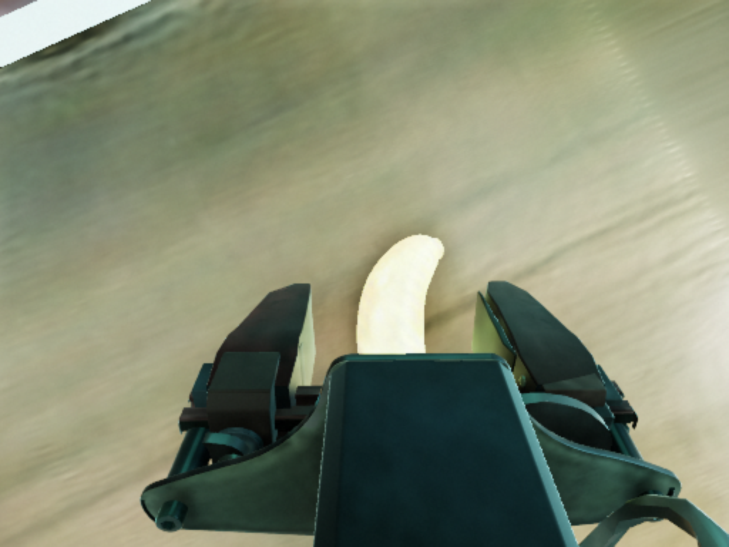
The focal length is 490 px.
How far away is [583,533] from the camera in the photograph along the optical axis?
0.187 m

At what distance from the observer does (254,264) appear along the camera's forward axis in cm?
18.6

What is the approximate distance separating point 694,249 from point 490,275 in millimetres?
79

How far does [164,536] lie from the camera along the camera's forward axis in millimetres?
186

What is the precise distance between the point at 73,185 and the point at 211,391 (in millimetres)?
130

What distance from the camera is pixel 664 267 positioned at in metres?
0.187

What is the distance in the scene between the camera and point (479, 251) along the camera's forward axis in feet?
0.611

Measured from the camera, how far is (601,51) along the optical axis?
18.6cm

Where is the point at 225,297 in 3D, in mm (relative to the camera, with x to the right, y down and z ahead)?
(-53, 9, 186)

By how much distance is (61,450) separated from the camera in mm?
186

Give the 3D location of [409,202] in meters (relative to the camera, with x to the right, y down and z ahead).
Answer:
(0.017, -0.027, 0.186)

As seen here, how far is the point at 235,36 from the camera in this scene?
185mm

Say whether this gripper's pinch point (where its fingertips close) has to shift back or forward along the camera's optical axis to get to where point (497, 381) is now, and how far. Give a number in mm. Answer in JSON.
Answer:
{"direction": "back", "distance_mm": 78}

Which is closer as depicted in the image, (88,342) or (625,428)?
(625,428)

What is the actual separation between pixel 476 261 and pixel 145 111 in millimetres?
138

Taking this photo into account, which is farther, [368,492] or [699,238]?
[699,238]

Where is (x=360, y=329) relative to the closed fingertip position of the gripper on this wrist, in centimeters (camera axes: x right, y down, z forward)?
(-1.0, 0.7, 1.9)

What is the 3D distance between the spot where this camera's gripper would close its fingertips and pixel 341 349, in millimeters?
44

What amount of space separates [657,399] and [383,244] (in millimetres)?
120

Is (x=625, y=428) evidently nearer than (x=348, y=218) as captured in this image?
Yes

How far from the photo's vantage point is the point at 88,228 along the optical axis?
0.607ft

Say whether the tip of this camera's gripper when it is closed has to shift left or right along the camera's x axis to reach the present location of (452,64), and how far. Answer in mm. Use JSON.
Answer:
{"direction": "right", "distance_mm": 25}

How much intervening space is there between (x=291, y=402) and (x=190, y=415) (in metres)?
0.022

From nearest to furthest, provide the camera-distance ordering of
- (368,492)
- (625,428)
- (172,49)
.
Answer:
(368,492) → (625,428) → (172,49)

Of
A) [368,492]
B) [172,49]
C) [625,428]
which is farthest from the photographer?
[172,49]

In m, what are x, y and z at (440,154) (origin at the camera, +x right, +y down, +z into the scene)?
(0.029, -0.045, 0.186)

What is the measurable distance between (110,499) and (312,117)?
16.4 centimetres
